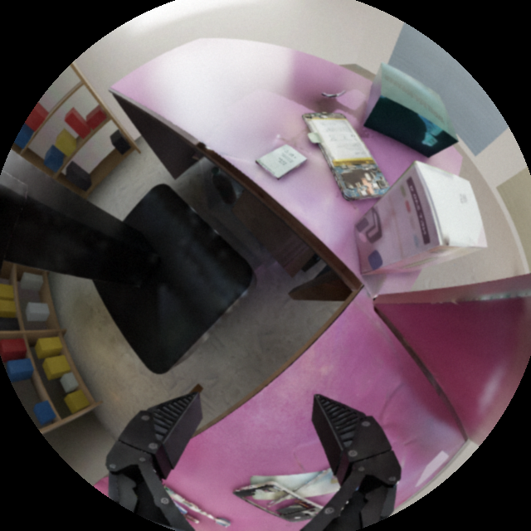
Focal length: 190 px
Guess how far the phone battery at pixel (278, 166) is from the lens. 208 mm.
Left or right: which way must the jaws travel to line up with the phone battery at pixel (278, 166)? Right.
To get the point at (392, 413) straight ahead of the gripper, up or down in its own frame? Down.
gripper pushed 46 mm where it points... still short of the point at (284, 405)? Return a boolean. False
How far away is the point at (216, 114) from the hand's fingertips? 378 mm.
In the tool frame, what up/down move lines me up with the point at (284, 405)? 29 mm down.
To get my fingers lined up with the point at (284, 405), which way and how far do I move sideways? 27 mm right.
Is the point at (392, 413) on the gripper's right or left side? Right.
